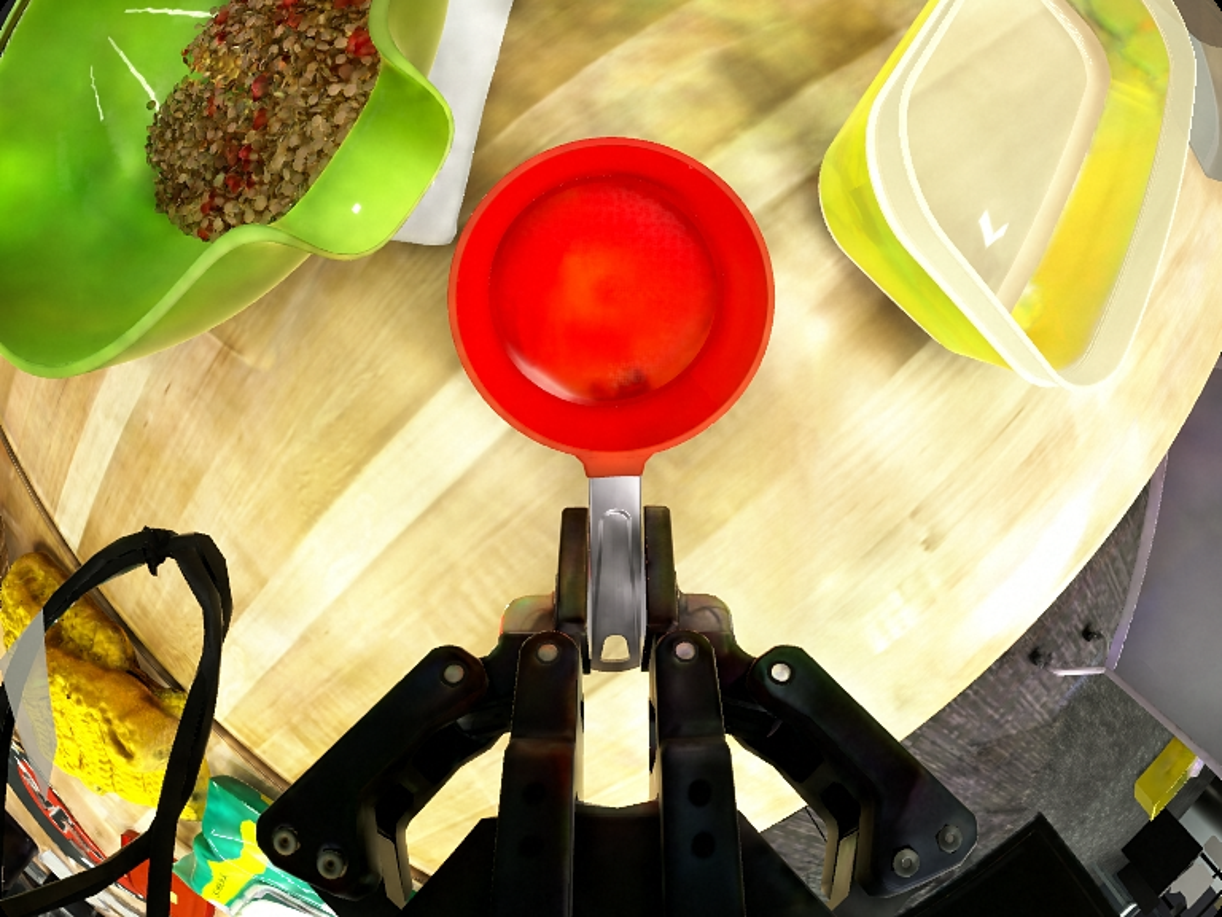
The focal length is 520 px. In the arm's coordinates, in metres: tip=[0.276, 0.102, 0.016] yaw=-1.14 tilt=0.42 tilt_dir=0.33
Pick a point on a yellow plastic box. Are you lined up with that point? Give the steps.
Yellow plastic box: at (1004, 112)
Where the gripper would land: (608, 484)
Gap right in the image ≈ 0.171 m
Gap up in the image ≈ 0.163 m
Image right, in the arm's axes = (cos(yaw), sin(yaw)) = (cos(-1.14), sin(-1.14)) = (0.418, -0.909)
Image up, in the arm's axes = (-sin(yaw), cos(yaw)) = (0.909, 0.418)
Move = gap right × image right + gap up × image up = 0.171 × (0.418, -0.909) + 0.163 × (0.909, 0.418) = (0.220, -0.087) m
Target = tip + move = (0.276, 0.102) + (0.220, -0.087) = (0.496, 0.015) m
Length of the move = √(0.220² + (-0.087)²) = 0.237 m
Lined up (within 0.02 m)? 0.237 ≥ 0.02, so no
